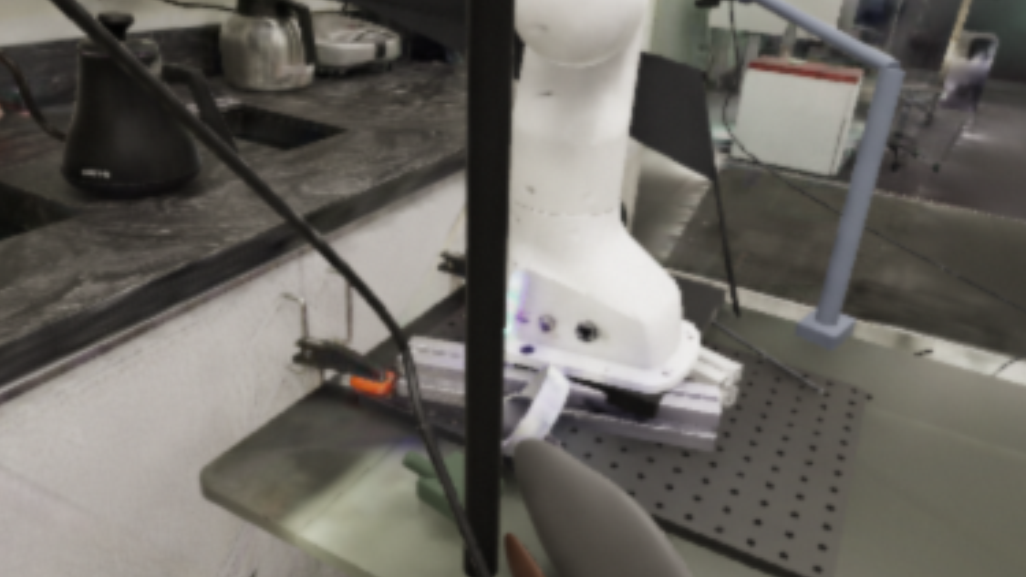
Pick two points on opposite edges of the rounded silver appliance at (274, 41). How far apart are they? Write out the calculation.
Actual span ≈ 17.5 cm
Edges: (218, 41), (314, 41)
Span in pixels = 314 - 218 = 96 px
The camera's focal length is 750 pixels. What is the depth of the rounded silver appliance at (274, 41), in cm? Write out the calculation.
Distance from the camera = focal length × actual span / span in pixels = 750 × 17.5 / 96 = 136.7 cm
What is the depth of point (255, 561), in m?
0.96
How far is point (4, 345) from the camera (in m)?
0.58
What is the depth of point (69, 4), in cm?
20.1
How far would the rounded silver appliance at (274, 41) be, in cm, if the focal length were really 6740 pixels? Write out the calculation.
Distance from the camera = focal length × actual span / span in pixels = 6740 × 17.5 / 96 = 1228.6 cm
